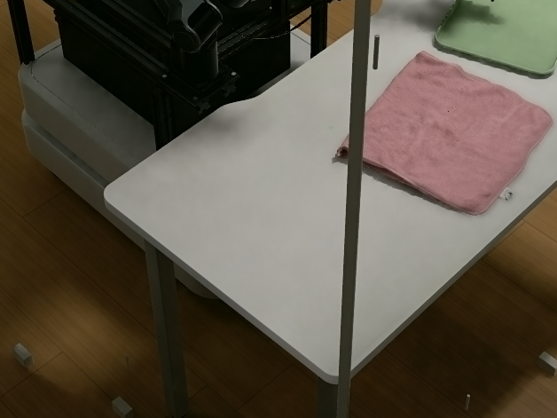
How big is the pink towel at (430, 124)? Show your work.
Real size ≈ 32.9 cm
Endpoints: (377, 99), (523, 169)
Size in the image = sqrt((523 - 377)^2 + (169 - 99)^2) = 162 px
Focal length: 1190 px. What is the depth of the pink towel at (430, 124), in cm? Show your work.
Depth = focal length * real size / size in the image = 1190 * 32.9 / 162 = 241.7 cm
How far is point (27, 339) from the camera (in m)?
2.931
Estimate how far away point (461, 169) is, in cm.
228.0
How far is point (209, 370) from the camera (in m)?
2.859
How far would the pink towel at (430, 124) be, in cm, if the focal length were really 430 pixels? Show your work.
Depth = focal length * real size / size in the image = 430 * 32.9 / 162 = 87.3 cm
